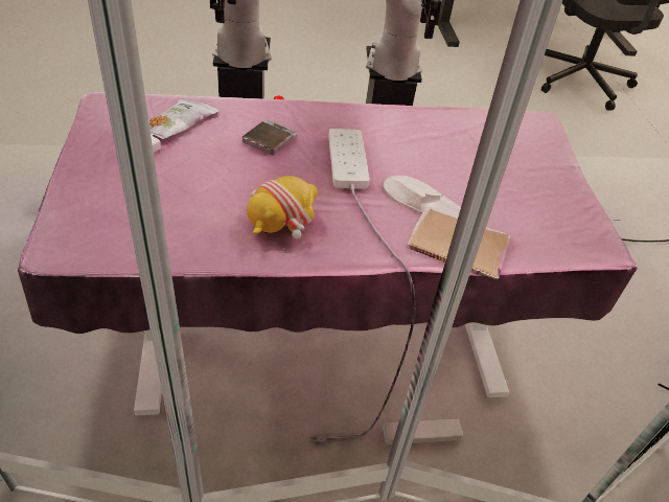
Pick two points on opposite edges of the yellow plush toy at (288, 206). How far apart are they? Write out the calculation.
Real span ≈ 14.8 cm
Opposite edges: (247, 202), (312, 209)
Apparent span = sqrt((312 - 247)^2 + (209 - 202)^2) = 65 px
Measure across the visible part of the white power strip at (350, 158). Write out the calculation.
Real span ≈ 9.4 cm
Opposite edges: (331, 160), (365, 157)
Apparent span = sqrt((365 - 331)^2 + (160 - 157)^2) = 34 px
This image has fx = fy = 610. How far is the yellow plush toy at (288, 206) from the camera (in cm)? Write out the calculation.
Distance = focal length * real span / apparent span = 610 * 14.8 / 65 = 138.9 cm
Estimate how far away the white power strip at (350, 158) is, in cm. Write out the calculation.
Distance = focal length * real span / apparent span = 610 * 9.4 / 34 = 168.6 cm
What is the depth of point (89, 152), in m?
1.561
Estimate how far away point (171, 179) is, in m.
1.523
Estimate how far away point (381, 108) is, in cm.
187.0
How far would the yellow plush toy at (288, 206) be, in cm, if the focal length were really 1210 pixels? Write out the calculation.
Distance = focal length * real span / apparent span = 1210 * 14.8 / 65 = 275.5 cm
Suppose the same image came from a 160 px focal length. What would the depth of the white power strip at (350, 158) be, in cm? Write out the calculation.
Distance = focal length * real span / apparent span = 160 * 9.4 / 34 = 44.2 cm
